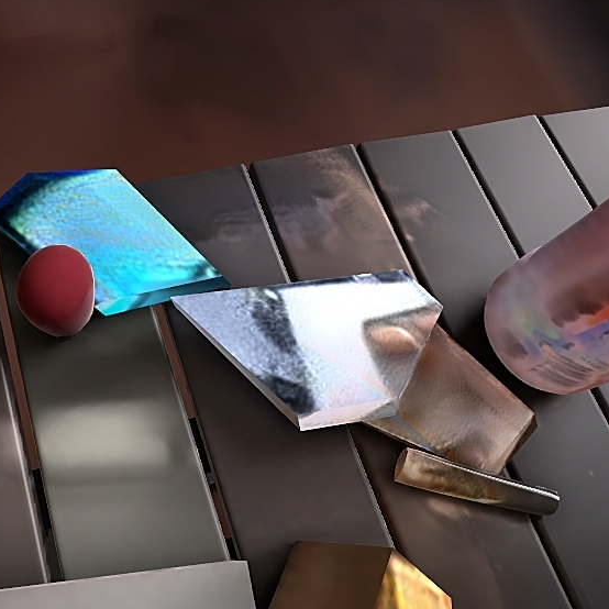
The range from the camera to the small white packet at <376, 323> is 22.8 cm.
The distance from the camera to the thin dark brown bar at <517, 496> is 22.4 cm.
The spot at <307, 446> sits 22.3 cm from the camera.
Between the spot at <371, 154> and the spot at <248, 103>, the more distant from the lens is the spot at <248, 103>.
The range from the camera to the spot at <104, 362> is 21.9 cm.
